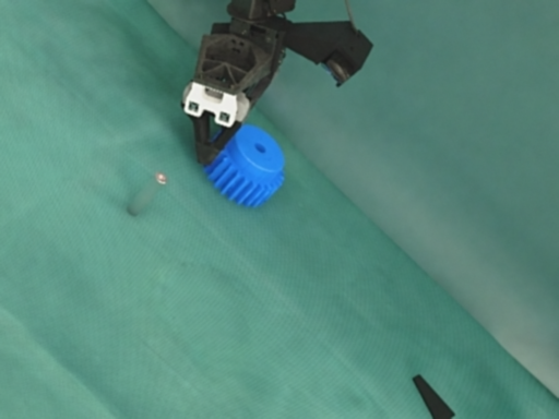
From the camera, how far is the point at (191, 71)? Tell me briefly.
The point at (191, 71) sits 117.6 cm from the camera.
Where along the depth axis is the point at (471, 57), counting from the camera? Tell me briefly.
From the lens, the point at (471, 57) is about 112.2 cm away.
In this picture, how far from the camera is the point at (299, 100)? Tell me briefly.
The camera sees the point at (299, 100) at a depth of 120.0 cm.
